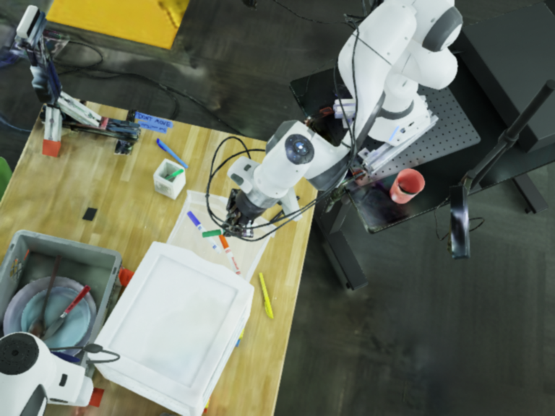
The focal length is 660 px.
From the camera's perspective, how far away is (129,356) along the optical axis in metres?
1.478

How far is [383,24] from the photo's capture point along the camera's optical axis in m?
1.347

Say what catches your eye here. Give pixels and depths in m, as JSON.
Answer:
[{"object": "dark brown spoon", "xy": [40, 329], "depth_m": 1.767}, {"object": "red cup", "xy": [412, 185], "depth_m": 2.027}]

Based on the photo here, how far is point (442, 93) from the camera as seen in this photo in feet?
7.283

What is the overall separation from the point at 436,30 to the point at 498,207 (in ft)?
5.630

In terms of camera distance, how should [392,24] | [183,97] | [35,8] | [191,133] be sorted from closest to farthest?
[392,24], [35,8], [191,133], [183,97]

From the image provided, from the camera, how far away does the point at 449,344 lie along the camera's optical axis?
2.656m

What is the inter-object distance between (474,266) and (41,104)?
2025 mm

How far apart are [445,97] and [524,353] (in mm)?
1150

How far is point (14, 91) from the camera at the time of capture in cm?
295.2

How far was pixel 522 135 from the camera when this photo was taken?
2150 mm

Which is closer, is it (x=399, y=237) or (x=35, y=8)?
(x=35, y=8)

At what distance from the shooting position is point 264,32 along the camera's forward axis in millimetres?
3223

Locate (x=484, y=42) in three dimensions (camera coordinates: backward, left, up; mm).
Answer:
(-2236, -702, 563)

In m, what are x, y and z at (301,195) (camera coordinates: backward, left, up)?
(-2.024, -0.074, 0.039)

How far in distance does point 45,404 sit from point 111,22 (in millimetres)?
2445

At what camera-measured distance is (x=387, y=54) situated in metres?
1.362

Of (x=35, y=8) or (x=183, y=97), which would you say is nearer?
(x=35, y=8)
